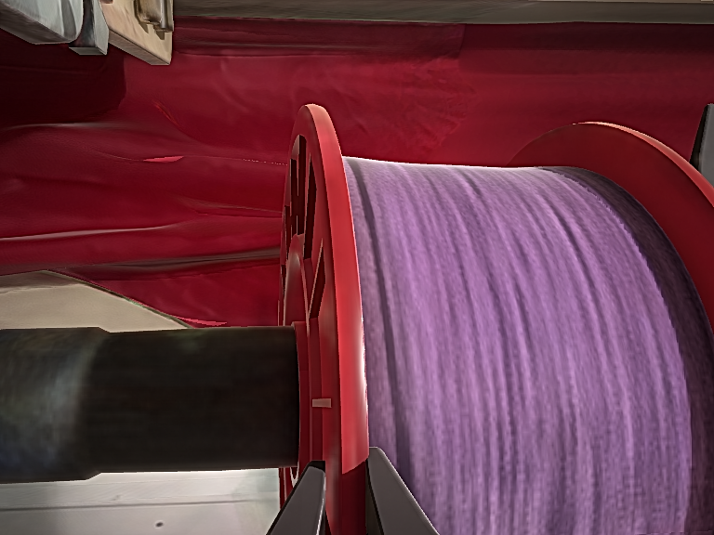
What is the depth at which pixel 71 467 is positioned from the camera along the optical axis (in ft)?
0.540

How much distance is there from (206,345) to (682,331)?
0.435 ft

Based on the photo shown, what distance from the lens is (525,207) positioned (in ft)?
0.505

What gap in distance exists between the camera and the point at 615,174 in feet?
0.567

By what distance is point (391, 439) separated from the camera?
0.114 metres

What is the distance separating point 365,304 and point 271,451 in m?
0.077

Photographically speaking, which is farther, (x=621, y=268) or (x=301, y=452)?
(x=301, y=452)

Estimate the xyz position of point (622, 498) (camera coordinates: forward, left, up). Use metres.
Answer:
(0.126, -0.059, -0.051)

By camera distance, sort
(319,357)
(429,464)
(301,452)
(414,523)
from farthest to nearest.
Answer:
(301,452) > (319,357) > (429,464) > (414,523)

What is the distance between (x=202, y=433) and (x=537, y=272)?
10.7 cm

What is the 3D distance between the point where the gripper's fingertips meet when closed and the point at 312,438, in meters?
0.029

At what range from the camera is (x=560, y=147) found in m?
0.204

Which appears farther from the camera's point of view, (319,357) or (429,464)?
(319,357)

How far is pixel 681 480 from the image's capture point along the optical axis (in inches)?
5.04

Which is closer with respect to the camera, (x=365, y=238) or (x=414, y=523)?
(x=414, y=523)

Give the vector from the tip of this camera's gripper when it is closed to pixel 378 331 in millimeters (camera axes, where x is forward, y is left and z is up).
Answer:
(11, -7, 27)

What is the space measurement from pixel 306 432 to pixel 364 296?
0.063 m

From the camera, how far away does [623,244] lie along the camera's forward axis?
0.147 meters

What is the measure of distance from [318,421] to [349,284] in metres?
0.047

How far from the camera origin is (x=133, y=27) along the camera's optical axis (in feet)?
1.740

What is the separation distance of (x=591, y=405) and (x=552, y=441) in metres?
0.013

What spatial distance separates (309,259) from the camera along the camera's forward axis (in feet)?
0.534

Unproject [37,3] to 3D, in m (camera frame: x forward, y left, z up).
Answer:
(0.273, 0.155, 0.128)

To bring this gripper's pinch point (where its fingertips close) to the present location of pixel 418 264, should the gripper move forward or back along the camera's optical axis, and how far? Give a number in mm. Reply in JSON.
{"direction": "forward", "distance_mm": 22}

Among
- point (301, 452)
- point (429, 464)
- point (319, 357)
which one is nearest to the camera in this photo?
point (429, 464)

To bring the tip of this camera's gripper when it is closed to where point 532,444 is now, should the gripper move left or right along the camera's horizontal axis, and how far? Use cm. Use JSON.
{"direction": "right", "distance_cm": 4.0}

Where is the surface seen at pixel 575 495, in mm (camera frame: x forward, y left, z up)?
(123, -47, -50)
